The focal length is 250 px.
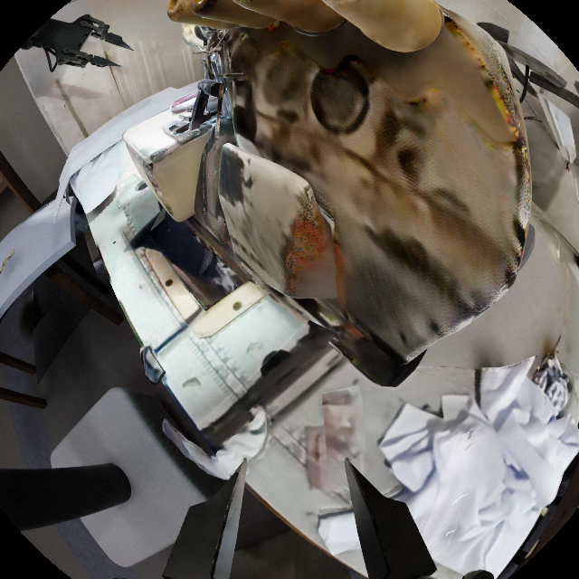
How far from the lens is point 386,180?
0.085 m

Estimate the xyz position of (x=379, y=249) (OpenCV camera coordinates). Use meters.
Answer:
(0.041, -0.018, 0.107)

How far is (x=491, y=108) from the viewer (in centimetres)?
4.0

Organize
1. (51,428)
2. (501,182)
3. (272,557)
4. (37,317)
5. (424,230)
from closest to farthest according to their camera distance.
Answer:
1. (501,182)
2. (424,230)
3. (272,557)
4. (51,428)
5. (37,317)

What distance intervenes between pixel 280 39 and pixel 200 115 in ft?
0.306

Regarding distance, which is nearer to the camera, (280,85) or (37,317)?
(280,85)

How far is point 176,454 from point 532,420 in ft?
2.476

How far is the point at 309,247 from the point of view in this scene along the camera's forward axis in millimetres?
128

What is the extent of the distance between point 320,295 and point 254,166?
93mm

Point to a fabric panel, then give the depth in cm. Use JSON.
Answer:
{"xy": [89, 190], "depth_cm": 25.9}

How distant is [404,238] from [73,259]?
1.182 meters

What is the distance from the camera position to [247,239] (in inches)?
6.35

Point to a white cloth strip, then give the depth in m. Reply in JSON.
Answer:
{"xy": [250, 433], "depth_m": 0.143}

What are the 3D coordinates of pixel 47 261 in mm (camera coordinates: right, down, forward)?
(-664, -78, 452)

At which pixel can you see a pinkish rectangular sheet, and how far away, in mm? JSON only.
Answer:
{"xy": [336, 422], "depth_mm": 148}

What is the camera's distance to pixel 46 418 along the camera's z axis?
0.702 meters

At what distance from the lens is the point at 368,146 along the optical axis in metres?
0.082

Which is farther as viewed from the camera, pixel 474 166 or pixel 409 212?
pixel 409 212

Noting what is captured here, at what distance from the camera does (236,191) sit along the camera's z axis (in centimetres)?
13.8

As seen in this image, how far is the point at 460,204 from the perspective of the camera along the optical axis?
0.221 feet
